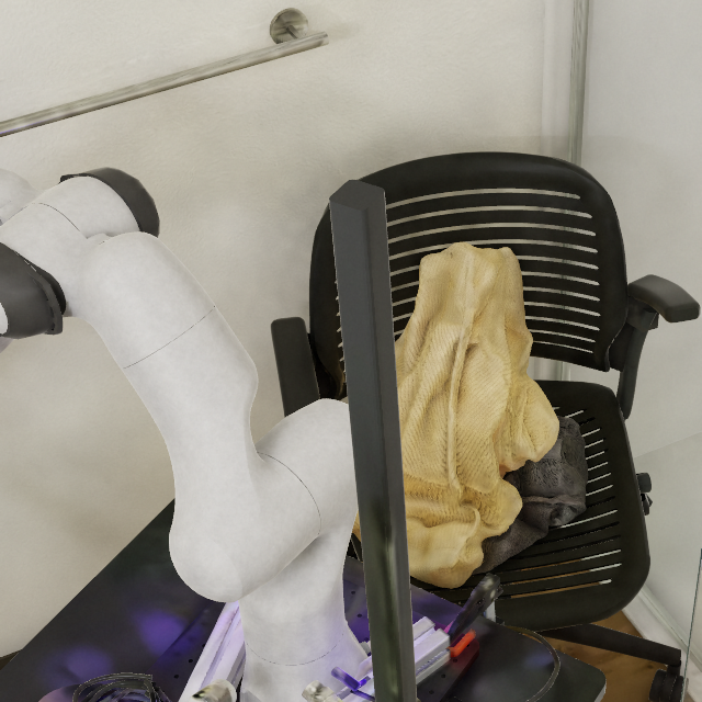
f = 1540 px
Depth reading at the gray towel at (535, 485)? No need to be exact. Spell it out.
Two hundred twenty-four centimetres

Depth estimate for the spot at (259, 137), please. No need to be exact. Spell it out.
Two hundred nineteen centimetres

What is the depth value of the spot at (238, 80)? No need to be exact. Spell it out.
Two hundred twelve centimetres

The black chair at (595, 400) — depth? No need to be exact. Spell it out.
Two hundred forty-two centimetres

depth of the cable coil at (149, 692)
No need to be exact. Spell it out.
One hundred fifty-nine centimetres

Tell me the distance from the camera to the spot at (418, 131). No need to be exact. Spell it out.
Two hundred thirty-one centimetres

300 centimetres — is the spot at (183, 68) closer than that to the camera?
Yes

